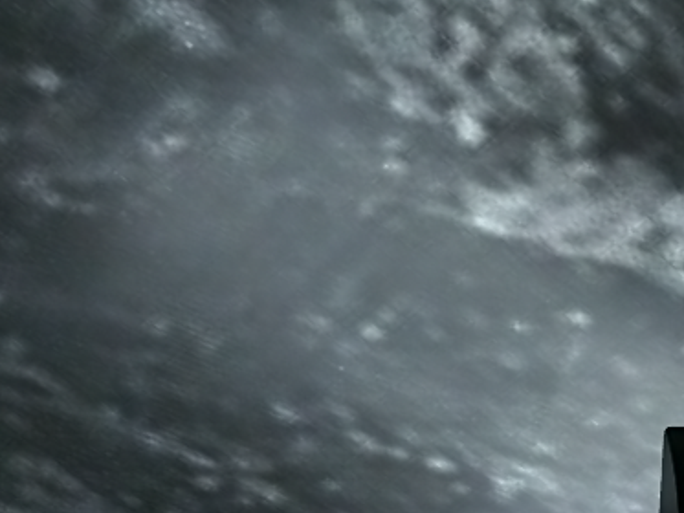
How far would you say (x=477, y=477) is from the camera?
28.7cm

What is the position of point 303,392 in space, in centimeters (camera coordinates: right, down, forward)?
(-0.6, 2.0, 28.0)

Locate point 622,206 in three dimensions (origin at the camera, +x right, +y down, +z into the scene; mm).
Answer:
(39, -7, 258)

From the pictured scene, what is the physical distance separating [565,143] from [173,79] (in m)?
0.054

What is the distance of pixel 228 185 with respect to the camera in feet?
0.860

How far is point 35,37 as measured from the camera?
9.93 inches

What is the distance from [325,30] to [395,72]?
11 mm

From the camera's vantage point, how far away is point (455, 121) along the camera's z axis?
25.3 centimetres

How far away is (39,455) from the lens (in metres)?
0.291

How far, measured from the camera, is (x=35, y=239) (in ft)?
0.884

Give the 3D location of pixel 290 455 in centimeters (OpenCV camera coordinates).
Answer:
(-0.8, 3.1, 28.7)

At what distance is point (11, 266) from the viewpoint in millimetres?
272

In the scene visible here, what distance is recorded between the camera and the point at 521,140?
0.254 metres

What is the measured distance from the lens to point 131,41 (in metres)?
0.251
